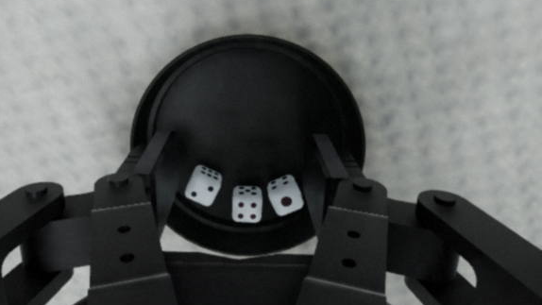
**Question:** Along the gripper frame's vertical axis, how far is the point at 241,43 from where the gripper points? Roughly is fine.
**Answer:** 4 centimeters up.

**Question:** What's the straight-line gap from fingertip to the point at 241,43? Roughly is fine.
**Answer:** 4 centimeters.

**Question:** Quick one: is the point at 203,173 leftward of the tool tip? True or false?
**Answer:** True.

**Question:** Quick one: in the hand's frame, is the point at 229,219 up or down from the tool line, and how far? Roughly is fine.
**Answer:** 3 centimeters down.

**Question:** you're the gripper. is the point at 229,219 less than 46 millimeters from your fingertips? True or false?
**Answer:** True.

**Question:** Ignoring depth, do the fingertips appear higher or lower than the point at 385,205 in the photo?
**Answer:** Higher.

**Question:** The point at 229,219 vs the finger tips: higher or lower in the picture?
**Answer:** Lower.

